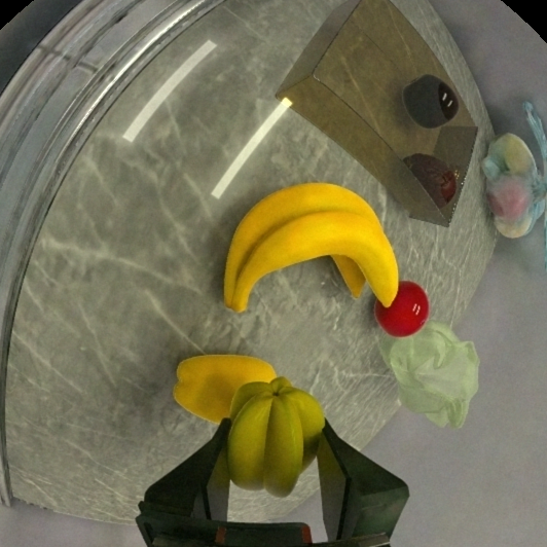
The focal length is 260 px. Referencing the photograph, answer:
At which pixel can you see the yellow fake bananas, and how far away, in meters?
(277, 226), 0.174 meters

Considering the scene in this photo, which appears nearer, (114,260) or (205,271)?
(114,260)

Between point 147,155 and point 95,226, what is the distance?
6.6cm

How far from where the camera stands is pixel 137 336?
203 mm

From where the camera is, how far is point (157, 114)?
15.6 centimetres

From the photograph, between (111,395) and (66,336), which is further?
(111,395)

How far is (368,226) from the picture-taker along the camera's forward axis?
0.178 metres

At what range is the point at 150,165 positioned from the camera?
16.8 centimetres

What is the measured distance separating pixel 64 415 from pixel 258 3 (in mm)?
455

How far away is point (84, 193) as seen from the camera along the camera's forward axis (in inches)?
5.95

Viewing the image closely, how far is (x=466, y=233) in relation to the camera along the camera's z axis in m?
0.396

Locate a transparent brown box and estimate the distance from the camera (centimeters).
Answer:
[390, 83], 16.2 centimeters

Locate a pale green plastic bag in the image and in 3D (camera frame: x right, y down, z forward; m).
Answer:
(438,375), at (0.264, 0.156, 0.330)

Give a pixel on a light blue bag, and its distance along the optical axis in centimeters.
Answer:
(515, 195), 32.4 centimeters

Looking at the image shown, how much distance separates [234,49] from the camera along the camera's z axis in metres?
0.159

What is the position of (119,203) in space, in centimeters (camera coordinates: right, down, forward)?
(-11.4, -5.5, 16.6)

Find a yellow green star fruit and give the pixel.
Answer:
(286,446)

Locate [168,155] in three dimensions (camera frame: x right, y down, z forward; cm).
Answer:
(-7.8, -9.0, 17.1)

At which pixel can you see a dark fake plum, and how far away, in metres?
[447,107], 0.191 metres

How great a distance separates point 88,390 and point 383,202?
1.236 feet

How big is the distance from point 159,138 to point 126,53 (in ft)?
0.271

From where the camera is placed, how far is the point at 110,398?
20.6cm

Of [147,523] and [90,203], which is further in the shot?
[90,203]
